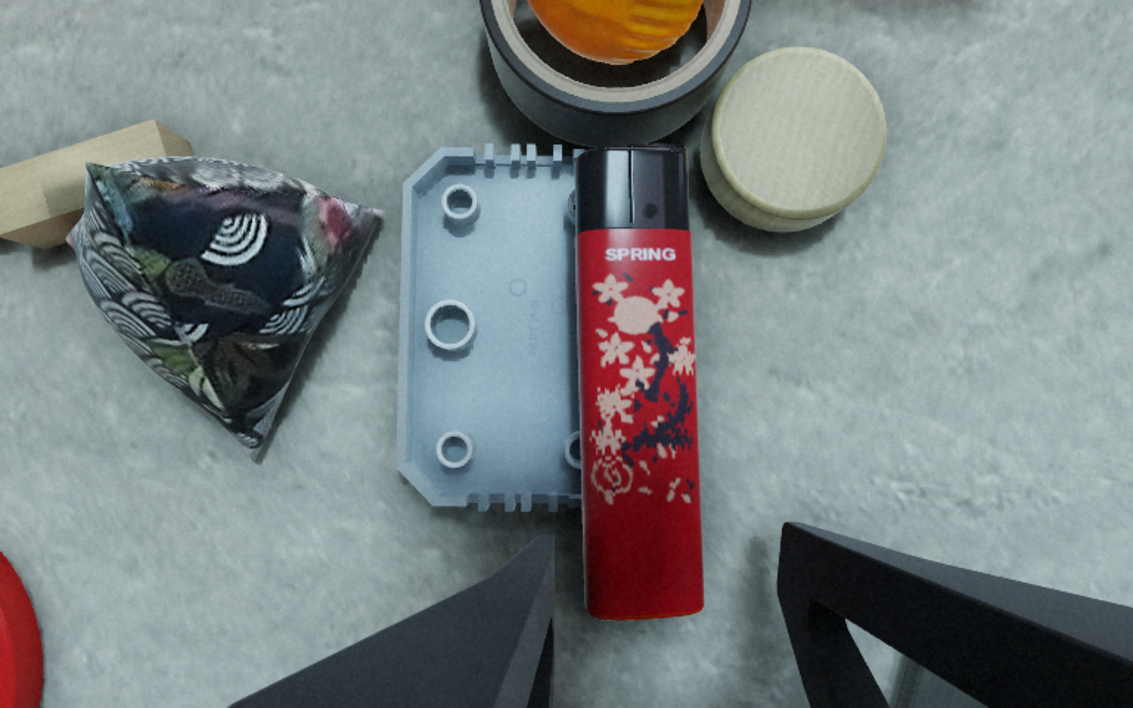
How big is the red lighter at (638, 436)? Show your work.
Actual size ~ 8.0 cm
Edges: (628, 144), (645, 619)
Apparent size = sqrt((645 - 628)**2 + (619 - 144)**2) = 475 px
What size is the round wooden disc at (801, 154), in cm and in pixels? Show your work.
Actual size ~ 3.2 cm
Edges: (743, 66), (839, 210)
Apparent size = sqrt((839 - 743)**2 + (210 - 66)**2) = 173 px
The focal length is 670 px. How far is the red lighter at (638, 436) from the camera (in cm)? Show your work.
Distance from the camera = focal length * actual size / apparent size = 670 * 8.0 / 475 = 11.3 cm
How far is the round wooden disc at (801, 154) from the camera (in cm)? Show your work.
Distance from the camera = focal length * actual size / apparent size = 670 * 3.2 / 173 = 12.4 cm
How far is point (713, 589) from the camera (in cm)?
13.0
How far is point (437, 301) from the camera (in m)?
0.130
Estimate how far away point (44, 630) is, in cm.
13.0
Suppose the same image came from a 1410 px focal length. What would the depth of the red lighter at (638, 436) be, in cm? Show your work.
Distance from the camera = focal length * actual size / apparent size = 1410 * 8.0 / 475 = 23.7 cm
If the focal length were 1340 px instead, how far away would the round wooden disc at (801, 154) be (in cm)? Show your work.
Distance from the camera = focal length * actual size / apparent size = 1340 * 3.2 / 173 = 24.8 cm
